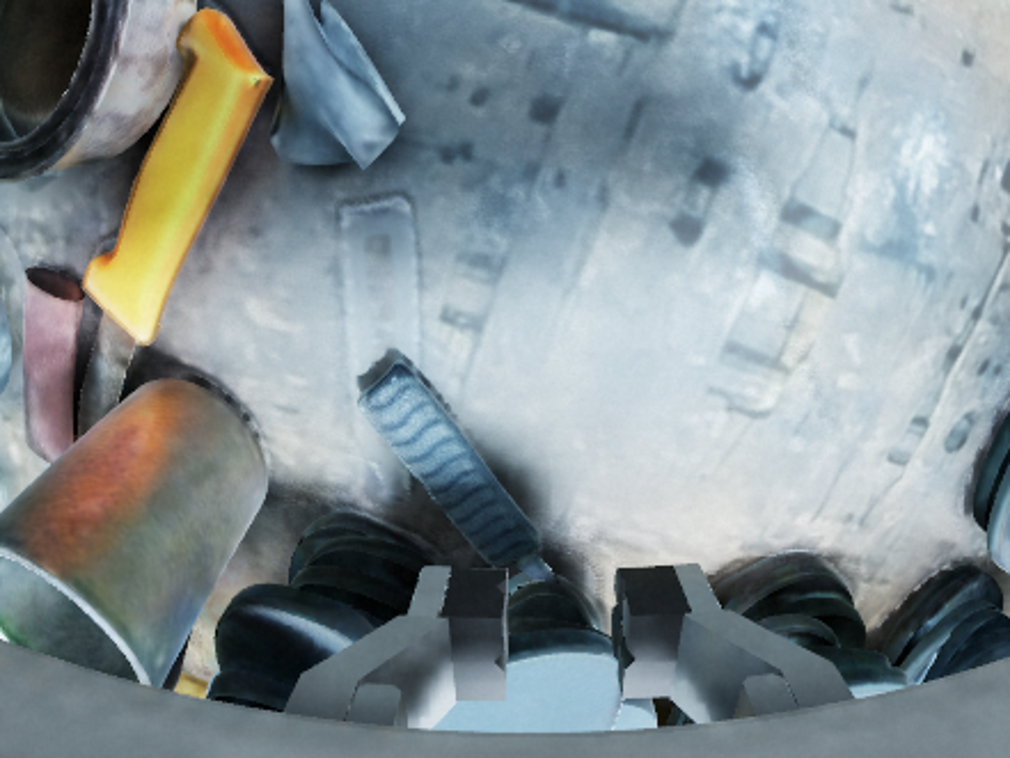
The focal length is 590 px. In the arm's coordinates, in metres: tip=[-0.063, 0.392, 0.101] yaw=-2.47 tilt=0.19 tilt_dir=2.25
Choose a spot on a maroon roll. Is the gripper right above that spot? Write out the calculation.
Maroon roll: pixel (65, 314)
Spot straight below the gripper: (545, 352)
Offset right in the image ≈ -0.192 m
Offset up in the image ≈ 0.027 m
Image right, in the arm's axes = (cos(yaw), sin(yaw)) = (cos(-2.47), sin(-2.47)) = (-0.783, -0.622)
Image up, in the arm's axes = (-sin(yaw), cos(yaw)) = (0.622, -0.783)
Move = offset right × image right + offset up × image up = -0.192 × (-0.783, -0.622) + 0.027 × (0.622, -0.783) = (0.167, 0.098) m
New position = tip + move = (-0.063, 0.392) + (0.167, 0.098) = (0.104, 0.490) m
Length of the move = √(0.167² + 0.098²) = 0.194 m
Lined up (within 0.02 m)? 0.194 ≥ 0.02, so no
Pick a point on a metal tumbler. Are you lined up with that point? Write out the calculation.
Metal tumbler: pixel (154, 500)
Spot straight below the gripper: (545, 352)
Offset right in the image ≈ -0.123 m
Offset up in the image ≈ -0.020 m
Image right, in the arm's axes = (cos(yaw), sin(yaw)) = (cos(-2.47), sin(-2.47)) = (-0.783, -0.622)
Image up, in the arm's axes = (-sin(yaw), cos(yaw)) = (0.622, -0.783)
Move = offset right × image right + offset up × image up = -0.123 × (-0.783, -0.622) + (-0.020) × (0.622, -0.783) = (0.084, 0.092) m
New position = tip + move = (-0.063, 0.392) + (0.084, 0.092) = (0.021, 0.484) m
Length of the move = √(0.084² + 0.092²) = 0.125 m
Lined up (within 0.02 m)? 0.125 ≥ 0.02, so no
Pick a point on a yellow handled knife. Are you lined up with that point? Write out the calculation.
Yellow handled knife: pixel (188, 143)
Spot straight below the gripper: (545, 352)
Offset right in the image ≈ -0.118 m
Offset up in the image ≈ 0.083 m
Image right, in the arm's axes = (cos(yaw), sin(yaw)) = (cos(-2.47), sin(-2.47)) = (-0.783, -0.622)
Image up, in the arm's axes = (-sin(yaw), cos(yaw)) = (0.622, -0.783)
Move = offset right × image right + offset up × image up = -0.118 × (-0.783, -0.622) + 0.083 × (0.622, -0.783) = (0.144, 0.008) m
New position = tip + move = (-0.063, 0.392) + (0.144, 0.008) = (0.081, 0.400) m
Length of the move = √(0.144² + 0.008²) = 0.144 m
Lined up (within 0.02 m)? 0.144 ≥ 0.02, so no
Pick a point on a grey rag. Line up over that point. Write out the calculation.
Grey rag: pixel (319, 67)
Spot straight below the gripper: (545, 352)
Offset right in the image ≈ -0.071 m
Offset up in the image ≈ 0.102 m
Image right, in the arm's axes = (cos(yaw), sin(yaw)) = (cos(-2.47), sin(-2.47)) = (-0.783, -0.622)
Image up, in the arm's axes = (-sin(yaw), cos(yaw)) = (0.622, -0.783)
Move = offset right × image right + offset up × image up = -0.071 × (-0.783, -0.622) + 0.102 × (0.622, -0.783) = (0.119, -0.036) m
New position = tip + move = (-0.063, 0.392) + (0.119, -0.036) = (0.056, 0.356) m
Length of the move = √(0.119² + (-0.036)²) = 0.124 m
Lined up before the move (within 0.02 m)? 0.124 ≥ 0.02, so no
